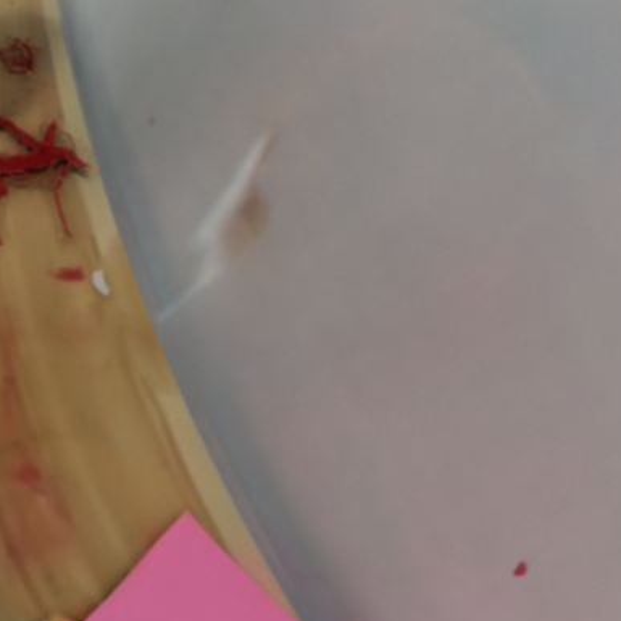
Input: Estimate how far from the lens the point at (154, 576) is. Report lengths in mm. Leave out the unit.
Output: 172
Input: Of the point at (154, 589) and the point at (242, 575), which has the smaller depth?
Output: point at (154, 589)
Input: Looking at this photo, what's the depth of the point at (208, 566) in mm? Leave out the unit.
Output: 198
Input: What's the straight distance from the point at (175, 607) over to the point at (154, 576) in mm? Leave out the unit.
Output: 21
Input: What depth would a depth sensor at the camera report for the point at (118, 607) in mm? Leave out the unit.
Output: 150
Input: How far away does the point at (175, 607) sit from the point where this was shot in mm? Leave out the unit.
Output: 170
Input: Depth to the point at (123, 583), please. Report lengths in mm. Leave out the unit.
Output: 159
